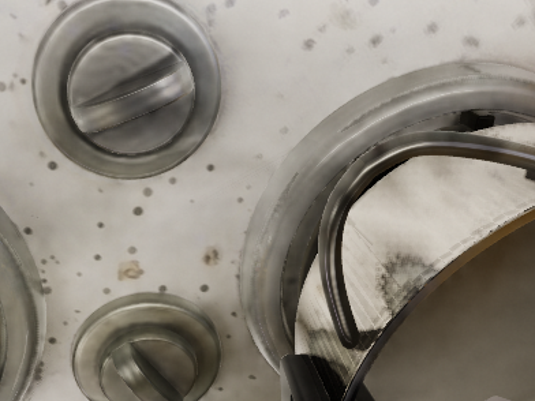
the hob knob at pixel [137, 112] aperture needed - 3.5 centimeters
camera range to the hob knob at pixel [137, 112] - 16.3 centimeters
